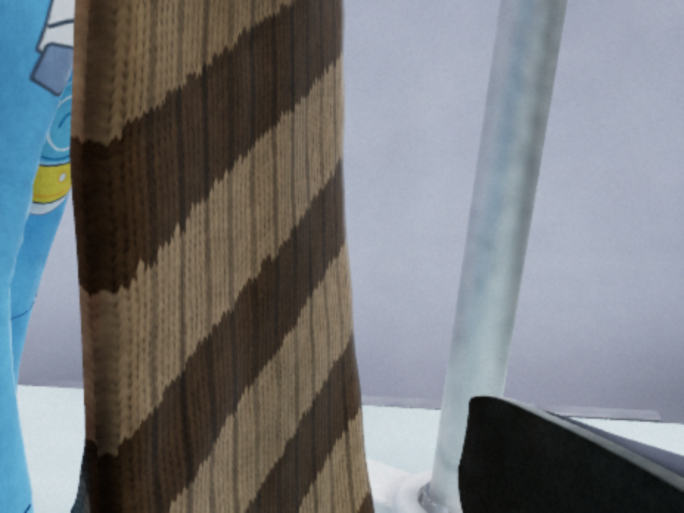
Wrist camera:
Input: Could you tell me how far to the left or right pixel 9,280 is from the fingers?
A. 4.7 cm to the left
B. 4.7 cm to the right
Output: A
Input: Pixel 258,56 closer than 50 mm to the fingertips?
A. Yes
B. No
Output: A
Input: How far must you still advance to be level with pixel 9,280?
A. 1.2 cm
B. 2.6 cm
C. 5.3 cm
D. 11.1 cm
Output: D
